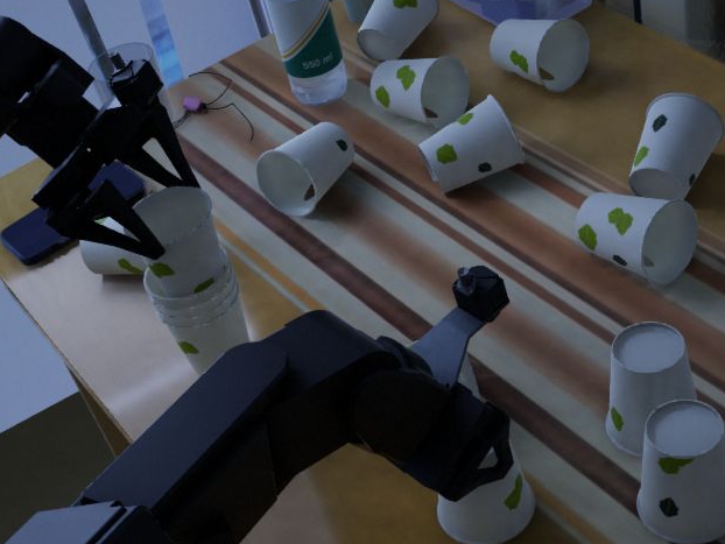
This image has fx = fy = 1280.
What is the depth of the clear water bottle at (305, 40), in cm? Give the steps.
True size ≈ 6.3 cm
Edge pixels: (278, 48), (336, 33)
Size in pixels = √((336 − 278)² + (48 − 33)²) = 60 px
Depth = focal length × true size ÷ size in pixels = 1280 × 6.3 ÷ 60 = 134.4 cm
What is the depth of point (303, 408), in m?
0.73
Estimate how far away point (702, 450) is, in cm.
85.2
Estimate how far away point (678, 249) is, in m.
1.10
